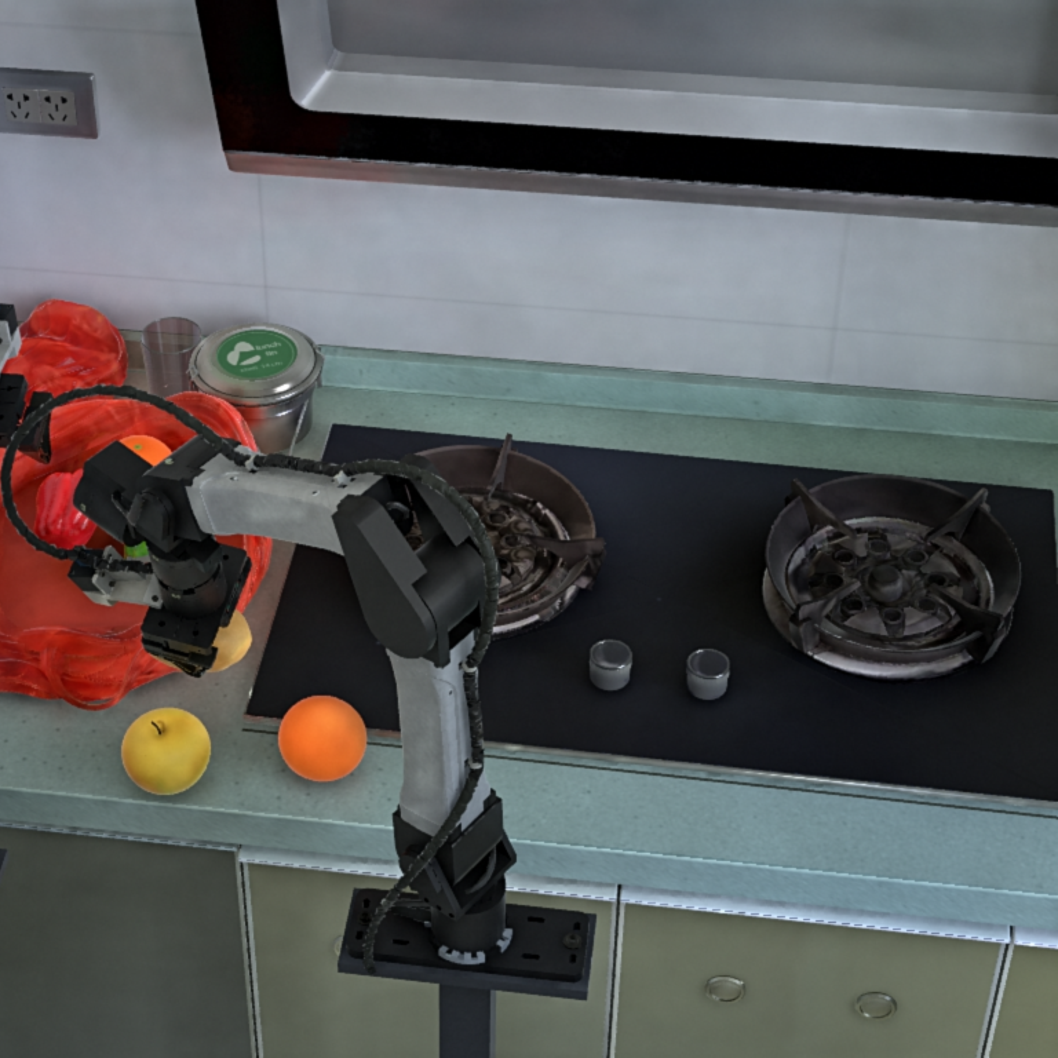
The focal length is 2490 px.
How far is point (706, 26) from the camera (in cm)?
228.4
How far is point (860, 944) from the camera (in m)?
2.231
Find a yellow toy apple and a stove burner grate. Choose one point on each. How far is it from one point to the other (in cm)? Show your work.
Yellow toy apple: pixel (161, 750), depth ≈ 220.6 cm
Stove burner grate: pixel (834, 502), depth ≈ 245.9 cm
Gap across the image ≈ 68.2 cm
Depth gap = 245.9 - 220.6 = 25.3 cm
Total distance = sqrt(gap across the image^2 + depth gap^2) = sqrt(68.2^2 + 25.3^2) = 72.7 cm
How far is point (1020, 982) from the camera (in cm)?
223.0
